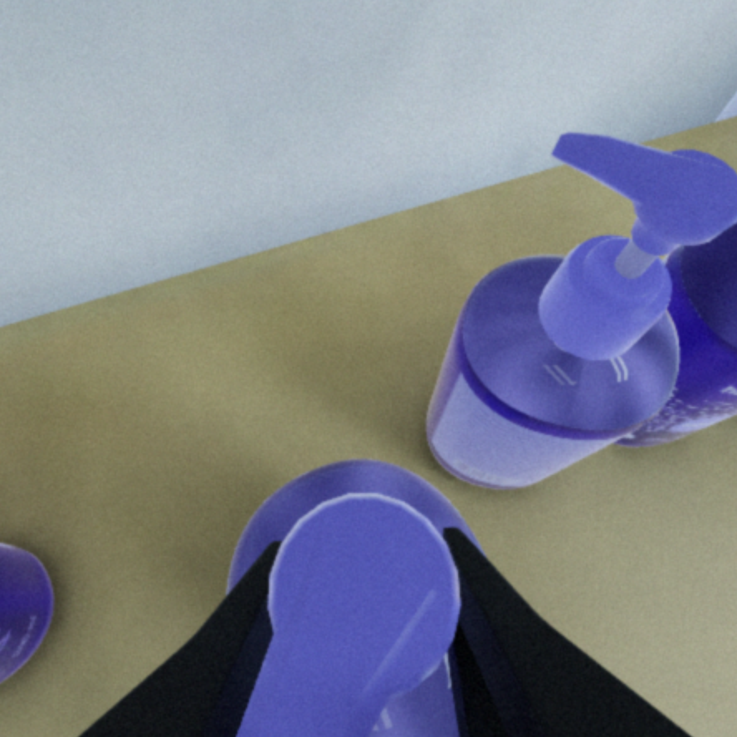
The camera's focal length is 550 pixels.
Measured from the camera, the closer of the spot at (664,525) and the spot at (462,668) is the spot at (462,668).
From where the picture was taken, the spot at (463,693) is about 9.1 centimetres away.
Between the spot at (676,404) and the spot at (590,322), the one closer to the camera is the spot at (590,322).
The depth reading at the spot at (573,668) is 6.3 centimetres.
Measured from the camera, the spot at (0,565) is 23.1 centimetres away.
